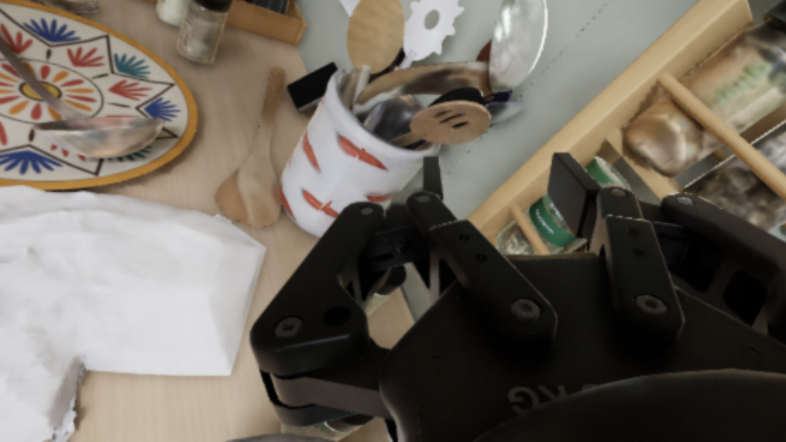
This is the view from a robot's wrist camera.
How far are the tips of the gripper jaws from the steel ladle seen at <100, 132>? Answer in a sentence.
The distance from the fingertips to the steel ladle seen at <100, 132> is 13.4 inches.

Gripper needs to go left or right to reach the slotted wooden spoon seen at <422, 127>? Answer in a sentence.
With the gripper as reference, the slotted wooden spoon seen at <422, 127> sits to the left.

Please estimate the fingertips' distance from the spice jar seen at <776, 72>. Answer in a sentence.
The distance separating the spice jar seen at <776, 72> from the fingertips is 6.2 inches.

Tell me how to nudge the arm so it's aiming right at the surface at <11, 312>. Answer in a sentence.
Centering the claw on the surface at <11, 312> means moving it 11.6 inches to the left and 4.2 inches down.

